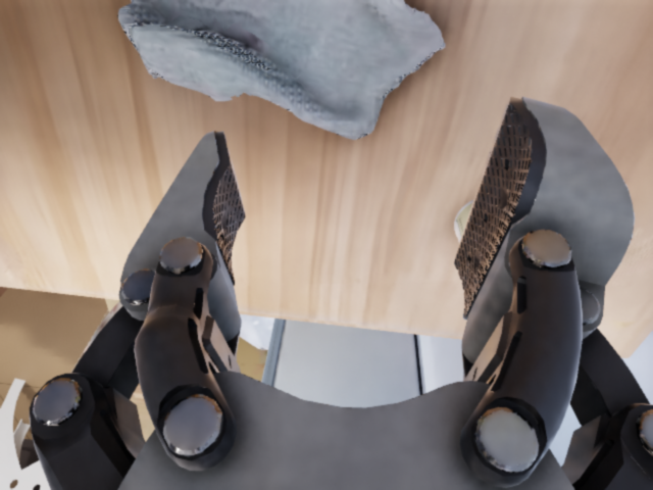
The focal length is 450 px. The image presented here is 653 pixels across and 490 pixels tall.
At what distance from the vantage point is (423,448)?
0.213ft

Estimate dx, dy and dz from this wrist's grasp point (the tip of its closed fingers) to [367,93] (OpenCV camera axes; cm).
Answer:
(1.0, -4.0, 8.2)

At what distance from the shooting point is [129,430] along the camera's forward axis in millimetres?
83

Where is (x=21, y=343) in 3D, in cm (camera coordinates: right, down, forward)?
(-110.1, 35.6, 164.2)

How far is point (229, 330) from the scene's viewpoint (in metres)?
0.105

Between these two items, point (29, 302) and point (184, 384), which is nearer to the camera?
point (184, 384)

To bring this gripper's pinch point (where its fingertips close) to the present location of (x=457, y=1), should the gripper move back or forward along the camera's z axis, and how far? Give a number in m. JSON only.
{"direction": "forward", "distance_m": 0.070}

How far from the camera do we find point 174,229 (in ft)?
0.326

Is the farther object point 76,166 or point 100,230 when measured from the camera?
point 100,230

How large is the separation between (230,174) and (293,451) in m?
0.068

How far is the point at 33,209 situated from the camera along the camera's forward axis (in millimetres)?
288

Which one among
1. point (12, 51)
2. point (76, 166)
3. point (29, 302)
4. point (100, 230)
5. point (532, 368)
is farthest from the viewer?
point (29, 302)

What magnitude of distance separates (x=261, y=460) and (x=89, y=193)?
0.852ft

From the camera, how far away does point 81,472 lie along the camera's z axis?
0.070 metres

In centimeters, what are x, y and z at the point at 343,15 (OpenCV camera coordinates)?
(0.7, -9.2, 18.2)

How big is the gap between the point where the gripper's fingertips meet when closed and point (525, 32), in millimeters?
128

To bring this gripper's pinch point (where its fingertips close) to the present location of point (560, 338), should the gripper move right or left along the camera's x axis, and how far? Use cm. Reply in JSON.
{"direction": "right", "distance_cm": 2.5}

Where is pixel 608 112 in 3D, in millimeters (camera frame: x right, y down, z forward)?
(139, -65, 224)

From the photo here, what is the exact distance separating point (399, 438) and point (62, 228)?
297mm

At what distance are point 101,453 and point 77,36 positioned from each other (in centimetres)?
21.5

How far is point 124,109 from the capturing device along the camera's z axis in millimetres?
241

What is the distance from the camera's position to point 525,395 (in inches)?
2.41

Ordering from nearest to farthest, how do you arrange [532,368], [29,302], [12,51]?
1. [532,368]
2. [12,51]
3. [29,302]

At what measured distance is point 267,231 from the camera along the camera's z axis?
0.286 meters

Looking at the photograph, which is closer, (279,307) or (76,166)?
(76,166)

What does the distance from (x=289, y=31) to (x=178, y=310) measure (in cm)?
14.9

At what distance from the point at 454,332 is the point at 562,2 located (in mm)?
218
